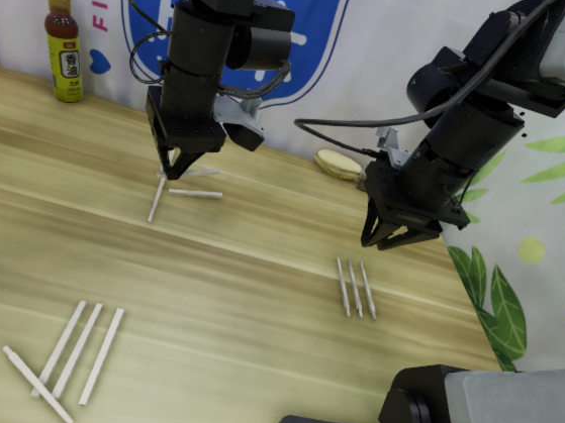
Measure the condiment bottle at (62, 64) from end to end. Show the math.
Physical size ≈ 15.4 cm
Edges: (60, 14), (65, 102)
Size in pixels = √((65 - 60)² + (102 - 14)²) = 88 px
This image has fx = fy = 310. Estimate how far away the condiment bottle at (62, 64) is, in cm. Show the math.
Depth = focal length × physical size / size in pixels = 310 × 15.4 / 88 = 54.2 cm
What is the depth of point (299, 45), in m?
0.542
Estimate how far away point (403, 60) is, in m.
0.534
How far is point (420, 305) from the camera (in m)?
0.464
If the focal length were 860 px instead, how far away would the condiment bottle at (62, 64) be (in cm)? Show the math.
Depth = focal length × physical size / size in pixels = 860 × 15.4 / 88 = 150.5 cm
